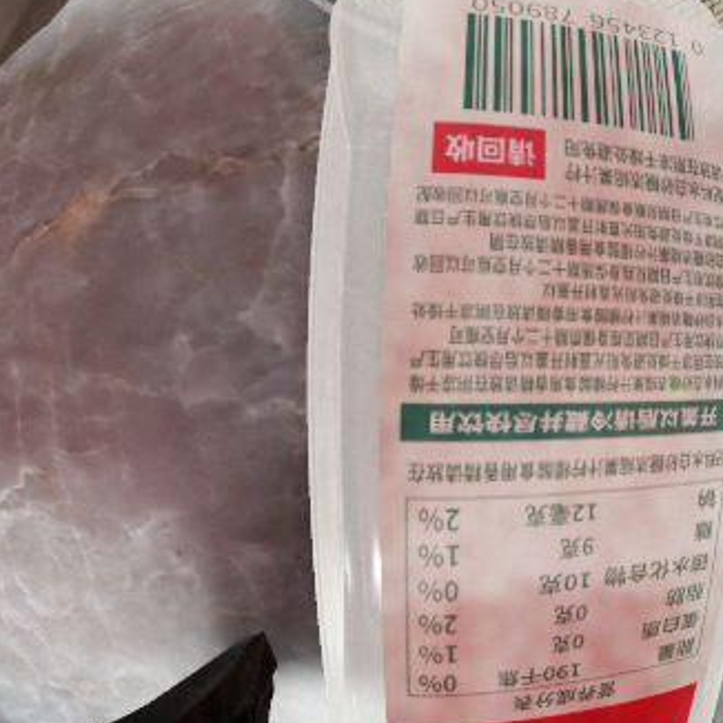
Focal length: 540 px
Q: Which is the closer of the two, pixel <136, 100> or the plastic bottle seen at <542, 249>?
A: It's the plastic bottle seen at <542, 249>.
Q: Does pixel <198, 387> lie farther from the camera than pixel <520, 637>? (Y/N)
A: Y
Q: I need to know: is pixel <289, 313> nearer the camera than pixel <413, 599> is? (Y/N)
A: N
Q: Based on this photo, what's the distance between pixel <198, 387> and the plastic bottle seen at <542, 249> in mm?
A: roughly 96 mm
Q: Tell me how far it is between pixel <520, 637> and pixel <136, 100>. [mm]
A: Estimated: 156 mm.
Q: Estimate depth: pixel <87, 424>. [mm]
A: Around 128 mm.
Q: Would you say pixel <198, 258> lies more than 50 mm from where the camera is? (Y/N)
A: Y
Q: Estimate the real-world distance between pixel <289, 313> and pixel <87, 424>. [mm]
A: Close to 62 mm.
